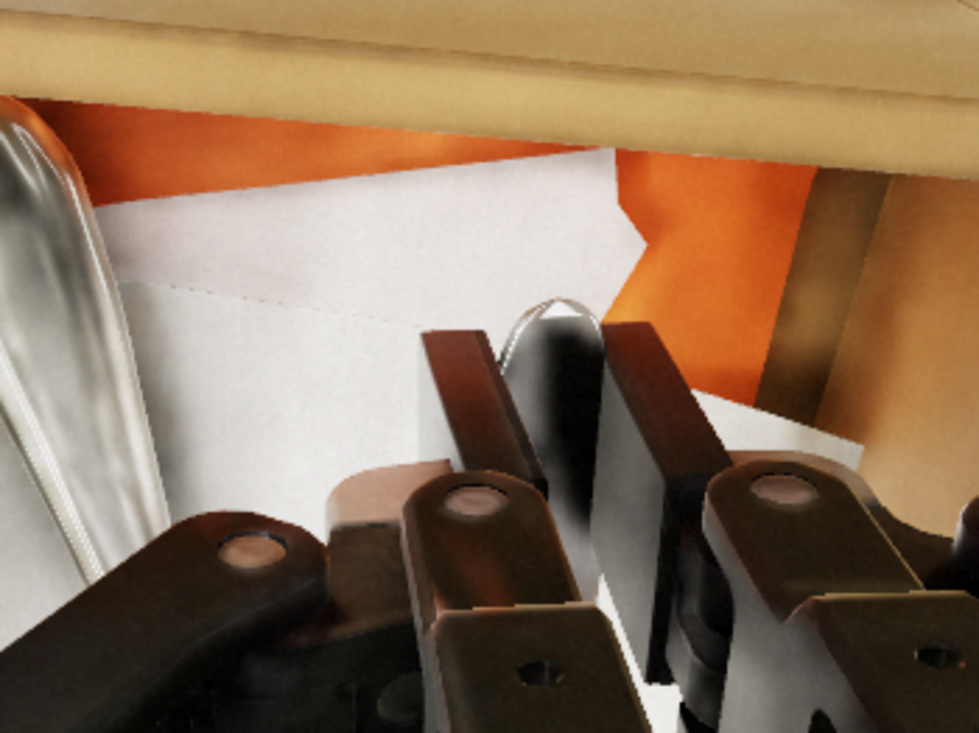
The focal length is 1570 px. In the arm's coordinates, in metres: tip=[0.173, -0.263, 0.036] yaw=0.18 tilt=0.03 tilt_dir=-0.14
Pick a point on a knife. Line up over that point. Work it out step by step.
Knife: at (74, 342)
Where the gripper would land: (478, 296)
Offset right in the image: about -0.051 m
Offset up in the image: about 0.000 m
Image right, in the arm's axes = (cos(yaw), sin(yaw)) = (cos(0.18), sin(0.18)) = (0.984, 0.179)
Image up, in the arm's axes = (-sin(yaw), cos(yaw)) = (-0.179, 0.984)
Move = offset right * image right + offset up * image up = -0.051 * (0.984, 0.179) + 0.000 * (-0.179, 0.984) = (-0.050, -0.009) m
New position = tip + move = (0.173, -0.263) + (-0.050, -0.009) = (0.123, -0.272) m
Distance to move = sqrt((-0.050)^2 + (-0.009)^2) = 0.051 m
Lined up before moving (within 0.02 m)? 0.051 >= 0.02, so no
